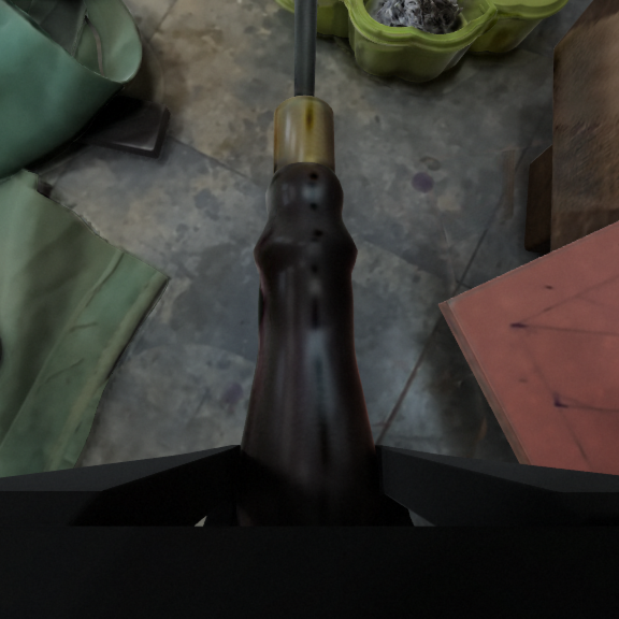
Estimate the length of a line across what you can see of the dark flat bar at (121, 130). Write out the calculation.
True size ≈ 4.3 cm
Opposite edges: (117, 150), (129, 96)
Apparent size = √((129 - 117)² + (150 - 96)²) = 55 px
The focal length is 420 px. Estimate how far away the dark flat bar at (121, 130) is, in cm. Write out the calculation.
Depth = focal length × true size / apparent size = 420 × 4.3 / 55 = 32.8 cm
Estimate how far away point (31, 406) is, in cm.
30.2
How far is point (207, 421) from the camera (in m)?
0.312
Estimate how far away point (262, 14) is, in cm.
35.4
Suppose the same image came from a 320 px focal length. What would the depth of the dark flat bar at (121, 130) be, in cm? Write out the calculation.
Depth = focal length × true size / apparent size = 320 × 4.3 / 55 = 25.0 cm
